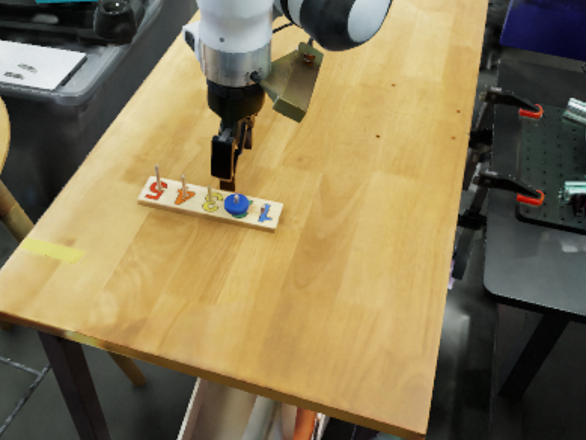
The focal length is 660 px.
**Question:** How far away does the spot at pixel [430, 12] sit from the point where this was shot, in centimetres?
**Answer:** 144 centimetres

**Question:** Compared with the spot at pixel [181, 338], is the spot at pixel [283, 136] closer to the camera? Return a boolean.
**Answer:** false

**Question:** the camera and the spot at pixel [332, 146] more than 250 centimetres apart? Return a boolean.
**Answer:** false

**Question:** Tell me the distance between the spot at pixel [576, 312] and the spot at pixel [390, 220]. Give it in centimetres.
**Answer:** 28 centimetres

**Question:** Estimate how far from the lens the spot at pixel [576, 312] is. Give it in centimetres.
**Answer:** 90 centimetres

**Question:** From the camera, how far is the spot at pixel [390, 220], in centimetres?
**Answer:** 100 centimetres

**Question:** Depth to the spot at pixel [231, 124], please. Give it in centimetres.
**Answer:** 83 centimetres

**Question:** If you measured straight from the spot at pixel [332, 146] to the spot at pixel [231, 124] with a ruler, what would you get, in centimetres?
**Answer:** 32 centimetres

